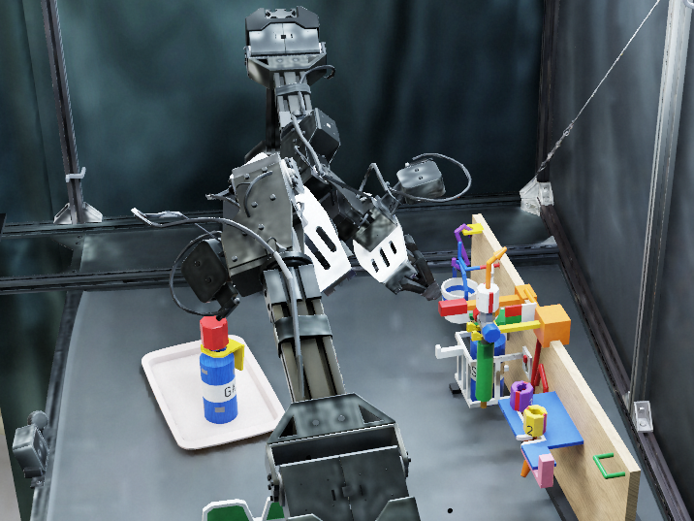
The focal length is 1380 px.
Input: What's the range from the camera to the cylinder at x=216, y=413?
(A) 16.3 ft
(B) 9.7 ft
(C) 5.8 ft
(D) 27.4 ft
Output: C
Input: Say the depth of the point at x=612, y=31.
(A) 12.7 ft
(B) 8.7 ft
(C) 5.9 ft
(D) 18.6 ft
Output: C
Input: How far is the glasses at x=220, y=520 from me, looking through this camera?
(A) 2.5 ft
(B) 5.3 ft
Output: B
